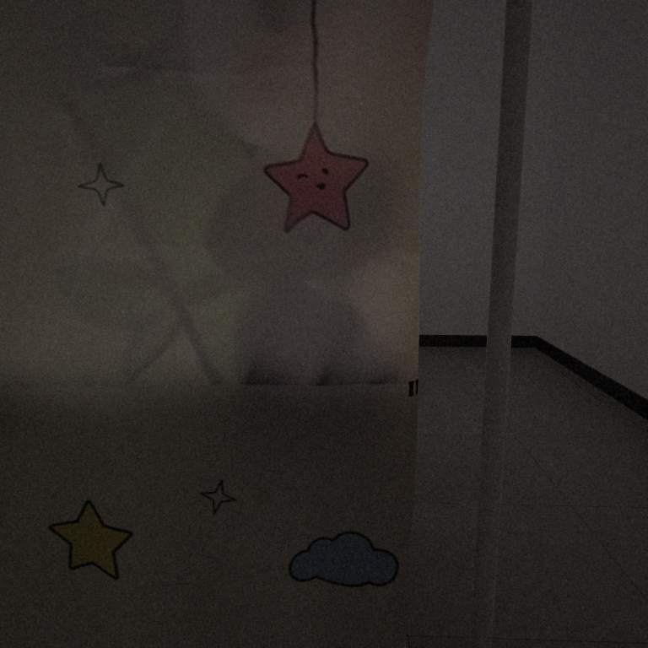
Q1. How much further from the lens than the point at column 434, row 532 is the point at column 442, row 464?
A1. 0.47 metres

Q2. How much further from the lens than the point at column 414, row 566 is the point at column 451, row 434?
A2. 0.92 metres

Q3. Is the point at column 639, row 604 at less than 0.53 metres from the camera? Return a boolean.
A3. false

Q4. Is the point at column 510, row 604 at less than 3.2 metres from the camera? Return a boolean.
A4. true

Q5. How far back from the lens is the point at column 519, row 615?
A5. 1.28 metres

